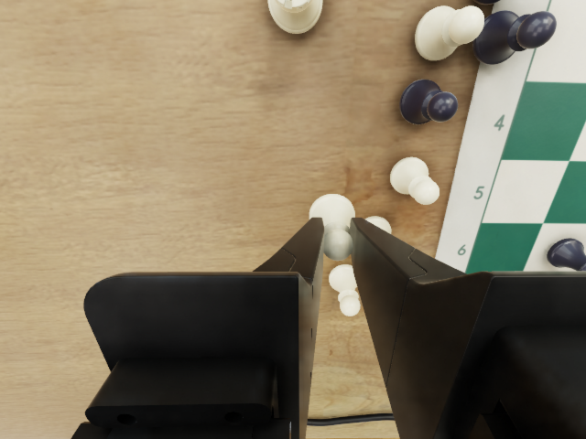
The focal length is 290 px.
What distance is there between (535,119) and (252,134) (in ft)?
0.476

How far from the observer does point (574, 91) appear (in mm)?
131

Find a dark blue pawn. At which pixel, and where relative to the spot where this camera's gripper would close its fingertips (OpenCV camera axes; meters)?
[527, 35], offset (0.068, -0.071, -0.016)

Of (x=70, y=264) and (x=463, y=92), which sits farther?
(x=70, y=264)

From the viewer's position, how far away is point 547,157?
0.146 m

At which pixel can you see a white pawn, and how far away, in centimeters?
(411, 176), 14.1 centimeters

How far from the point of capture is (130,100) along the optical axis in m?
0.147

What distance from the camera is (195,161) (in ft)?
0.521

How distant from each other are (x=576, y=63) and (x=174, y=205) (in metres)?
0.216

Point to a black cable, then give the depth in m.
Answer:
(347, 421), 0.252 m

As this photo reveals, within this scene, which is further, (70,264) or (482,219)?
(70,264)

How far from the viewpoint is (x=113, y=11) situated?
0.430 ft

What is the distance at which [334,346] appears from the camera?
21.8 cm

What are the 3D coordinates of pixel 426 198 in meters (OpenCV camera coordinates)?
(0.061, -0.009, 0.126)

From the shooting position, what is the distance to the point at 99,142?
6.18 inches

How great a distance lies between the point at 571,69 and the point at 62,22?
23.3 cm

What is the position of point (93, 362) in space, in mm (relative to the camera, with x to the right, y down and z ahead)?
(-150, 109, 233)

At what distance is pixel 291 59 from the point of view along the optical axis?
13.5cm

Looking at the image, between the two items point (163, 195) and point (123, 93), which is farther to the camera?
point (163, 195)

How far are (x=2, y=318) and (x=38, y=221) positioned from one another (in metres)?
0.092
